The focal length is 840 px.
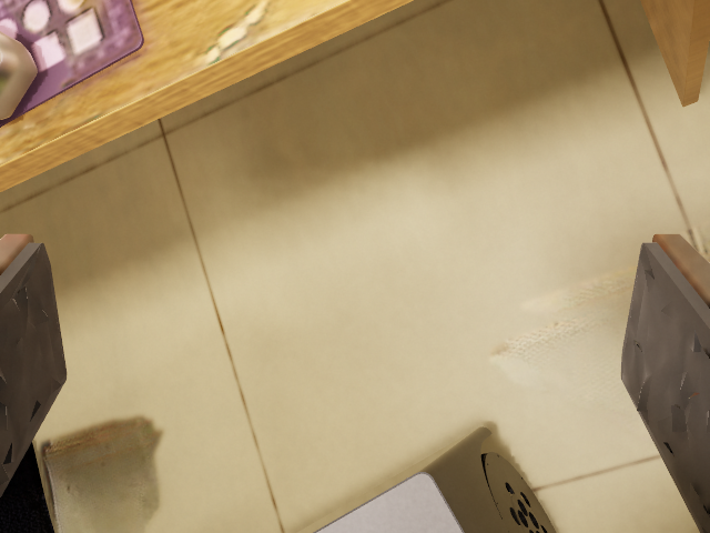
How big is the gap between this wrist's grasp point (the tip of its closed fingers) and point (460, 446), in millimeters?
769

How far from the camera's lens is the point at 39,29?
357 mm

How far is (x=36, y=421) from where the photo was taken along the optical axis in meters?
0.120

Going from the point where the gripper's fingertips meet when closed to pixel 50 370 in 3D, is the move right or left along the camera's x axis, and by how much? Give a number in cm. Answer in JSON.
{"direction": "left", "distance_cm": 4.4}

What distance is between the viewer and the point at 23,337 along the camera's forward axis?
116mm

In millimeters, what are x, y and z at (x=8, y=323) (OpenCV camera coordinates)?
(-46, 8, 111)

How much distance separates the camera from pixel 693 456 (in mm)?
104

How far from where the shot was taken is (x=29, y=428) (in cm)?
11.8

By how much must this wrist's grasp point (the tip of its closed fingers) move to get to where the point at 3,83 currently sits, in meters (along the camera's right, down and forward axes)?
(-0.139, -0.080, 0.209)

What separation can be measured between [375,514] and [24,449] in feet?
2.217

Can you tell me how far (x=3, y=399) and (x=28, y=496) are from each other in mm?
1241

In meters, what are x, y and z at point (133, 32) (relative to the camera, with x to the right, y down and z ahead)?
(-0.089, -0.094, 0.340)

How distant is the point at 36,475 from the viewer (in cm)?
125.7

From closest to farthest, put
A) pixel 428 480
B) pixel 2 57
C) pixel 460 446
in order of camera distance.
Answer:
pixel 2 57, pixel 428 480, pixel 460 446

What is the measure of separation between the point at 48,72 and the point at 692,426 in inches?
12.58

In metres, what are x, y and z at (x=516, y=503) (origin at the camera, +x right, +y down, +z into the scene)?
(0.177, 0.260, 0.925)

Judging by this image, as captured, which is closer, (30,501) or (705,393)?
(705,393)

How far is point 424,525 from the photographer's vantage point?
0.744 metres

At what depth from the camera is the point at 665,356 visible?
114 millimetres

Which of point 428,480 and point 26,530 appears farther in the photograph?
point 26,530

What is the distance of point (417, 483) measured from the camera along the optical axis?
74.7 cm

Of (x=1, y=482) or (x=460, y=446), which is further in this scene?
(x=460, y=446)

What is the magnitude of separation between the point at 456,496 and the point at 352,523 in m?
0.098

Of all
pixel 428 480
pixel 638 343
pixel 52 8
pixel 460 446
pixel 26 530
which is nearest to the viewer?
pixel 638 343

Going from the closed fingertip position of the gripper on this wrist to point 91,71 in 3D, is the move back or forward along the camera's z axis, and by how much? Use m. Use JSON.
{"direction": "forward", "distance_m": 0.217}

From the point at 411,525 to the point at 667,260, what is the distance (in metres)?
0.671

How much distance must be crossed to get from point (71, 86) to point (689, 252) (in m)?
0.294
